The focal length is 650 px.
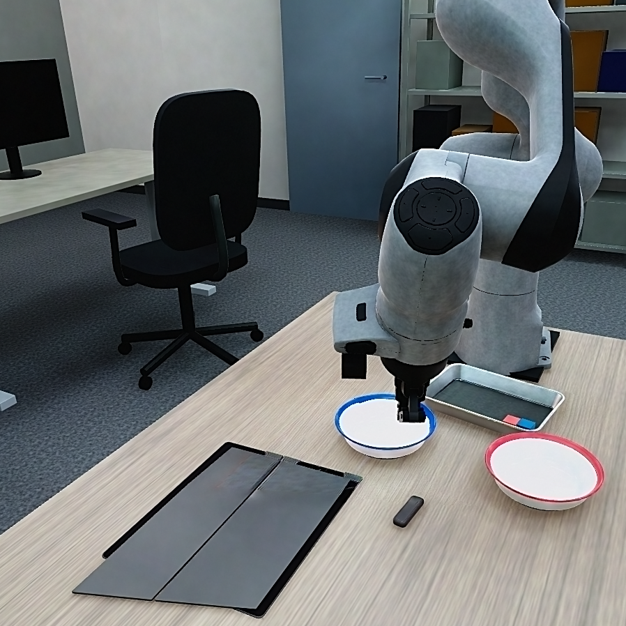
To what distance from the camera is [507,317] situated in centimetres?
106.9

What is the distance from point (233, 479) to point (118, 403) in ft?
5.81

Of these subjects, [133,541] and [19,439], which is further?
[19,439]

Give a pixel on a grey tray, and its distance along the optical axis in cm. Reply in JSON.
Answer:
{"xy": [473, 417], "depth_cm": 95.4}

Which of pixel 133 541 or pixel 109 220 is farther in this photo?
pixel 109 220

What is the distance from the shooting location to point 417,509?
0.79m

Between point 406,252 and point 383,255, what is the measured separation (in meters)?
0.03

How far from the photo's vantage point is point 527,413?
986mm

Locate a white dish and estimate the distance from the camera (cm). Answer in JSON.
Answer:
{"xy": [568, 470], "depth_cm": 84.6}

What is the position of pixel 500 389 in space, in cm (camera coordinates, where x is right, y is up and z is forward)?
(30.5, -12.4, 104.6)

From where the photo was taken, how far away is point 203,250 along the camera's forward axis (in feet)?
8.78

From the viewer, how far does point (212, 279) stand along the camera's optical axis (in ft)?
8.30

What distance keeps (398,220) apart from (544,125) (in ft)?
0.66

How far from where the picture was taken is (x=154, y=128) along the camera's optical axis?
6.989 feet

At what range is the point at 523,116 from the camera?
92.7 centimetres

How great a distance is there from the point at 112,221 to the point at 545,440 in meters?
1.83

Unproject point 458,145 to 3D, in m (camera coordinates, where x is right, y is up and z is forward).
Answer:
(0.229, 0.264, 1.021)

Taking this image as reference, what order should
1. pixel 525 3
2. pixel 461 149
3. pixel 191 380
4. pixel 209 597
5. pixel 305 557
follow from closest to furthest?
pixel 525 3
pixel 209 597
pixel 305 557
pixel 461 149
pixel 191 380

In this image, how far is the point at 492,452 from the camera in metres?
0.85
